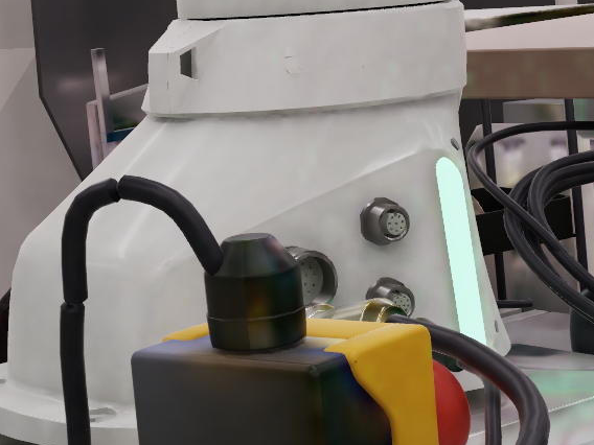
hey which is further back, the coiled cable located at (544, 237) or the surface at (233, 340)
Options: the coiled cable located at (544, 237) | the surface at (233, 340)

the coiled cable located at (544, 237)

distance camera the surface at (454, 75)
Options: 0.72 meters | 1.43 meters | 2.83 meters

0.72 meters

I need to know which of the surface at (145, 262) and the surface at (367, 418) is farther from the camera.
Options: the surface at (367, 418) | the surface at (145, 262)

the surface at (145, 262)

